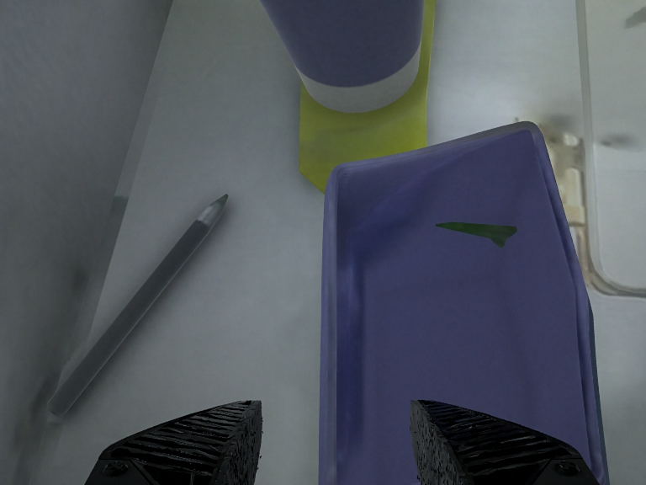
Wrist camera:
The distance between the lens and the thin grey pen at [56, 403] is 12.5 inches.
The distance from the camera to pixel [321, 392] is 8.8 inches.
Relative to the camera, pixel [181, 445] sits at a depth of 6.0 inches.
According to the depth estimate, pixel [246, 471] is 6.5 inches from the camera.
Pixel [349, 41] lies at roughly 12.4 inches from the camera.
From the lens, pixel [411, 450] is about 11.4 inches away.
